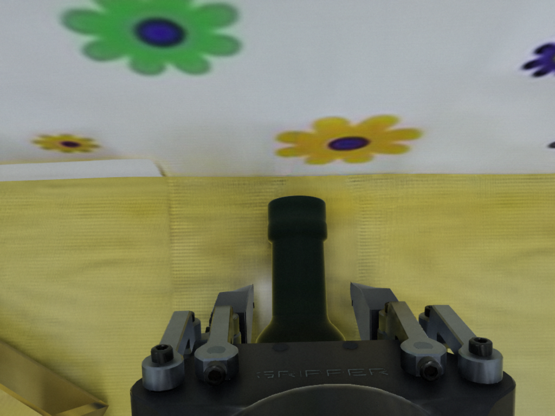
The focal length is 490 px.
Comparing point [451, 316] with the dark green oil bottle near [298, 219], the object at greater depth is the dark green oil bottle near [298, 219].
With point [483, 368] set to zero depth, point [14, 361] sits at 14.9 cm.
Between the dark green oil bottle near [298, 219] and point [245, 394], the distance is 14.0 cm.
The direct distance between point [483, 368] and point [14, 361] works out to 24.6 cm.
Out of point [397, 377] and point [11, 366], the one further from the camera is point [11, 366].
